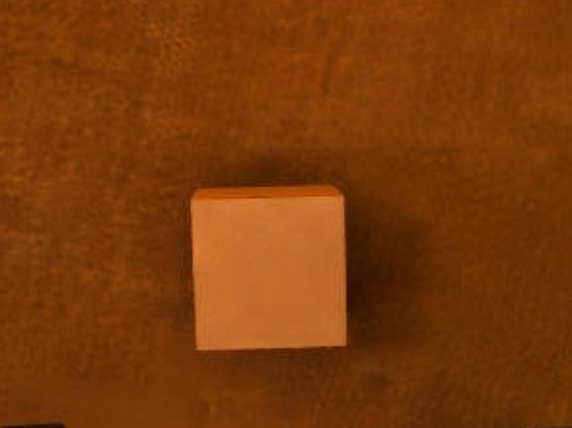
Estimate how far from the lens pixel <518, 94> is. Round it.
Close to 0.23m.
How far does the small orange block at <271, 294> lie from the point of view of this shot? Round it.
Somewhere near 0.20m.
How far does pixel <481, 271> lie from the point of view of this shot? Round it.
Somewhere near 0.23m.
